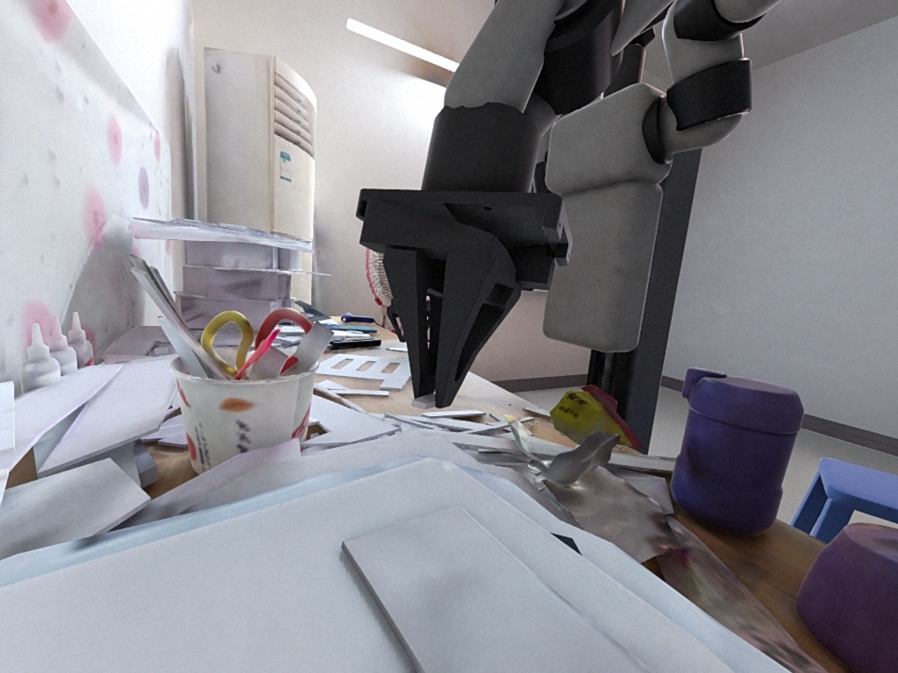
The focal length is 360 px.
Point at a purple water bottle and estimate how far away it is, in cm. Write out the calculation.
Pixel: (735, 499)
Endpoints: (717, 527), (741, 426)
Size in pixels = √((741 − 717)² + (527 − 426)²) = 104 px
True size ≈ 8.6 cm
Distance = focal length × true size / size in pixels = 360 × 8.6 / 104 = 29.8 cm
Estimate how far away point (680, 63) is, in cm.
49.1
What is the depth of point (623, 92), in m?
0.54
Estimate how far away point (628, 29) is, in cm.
16.8
